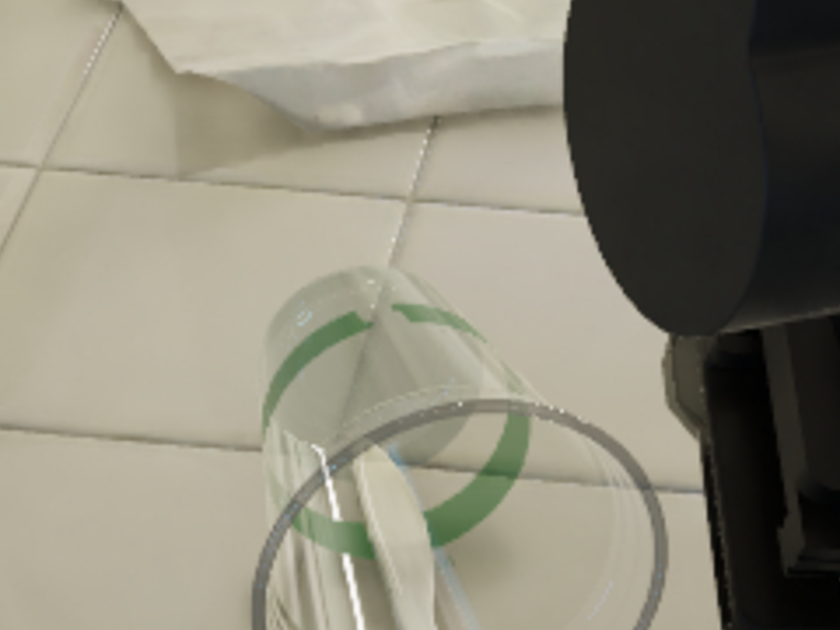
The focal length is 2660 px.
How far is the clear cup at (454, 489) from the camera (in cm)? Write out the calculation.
Real size ~ 8.8 cm
Endpoints: (266, 487), (653, 492)
Size in the image = sqrt((653 - 266)**2 + (492 - 487)**2) = 387 px
Distance from the camera = focal length * real size / size in the image = 2660 * 8.8 / 387 = 60.5 cm
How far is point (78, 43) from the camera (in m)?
0.83
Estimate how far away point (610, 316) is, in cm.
74.0
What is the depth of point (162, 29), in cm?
83.3
